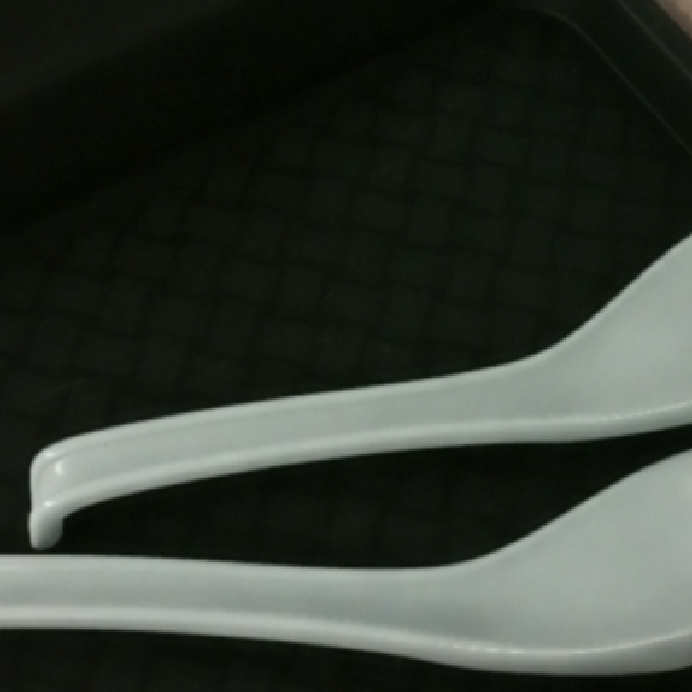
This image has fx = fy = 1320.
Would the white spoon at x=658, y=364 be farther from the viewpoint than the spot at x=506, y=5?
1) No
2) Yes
1)

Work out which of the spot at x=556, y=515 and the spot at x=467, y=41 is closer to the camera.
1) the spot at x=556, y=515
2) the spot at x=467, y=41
1)

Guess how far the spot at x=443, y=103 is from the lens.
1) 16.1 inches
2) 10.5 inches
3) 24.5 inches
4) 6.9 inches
2)

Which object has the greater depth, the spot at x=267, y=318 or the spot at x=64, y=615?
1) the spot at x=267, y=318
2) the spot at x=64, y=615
1)

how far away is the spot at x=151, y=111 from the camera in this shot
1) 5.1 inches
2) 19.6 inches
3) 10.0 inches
3)

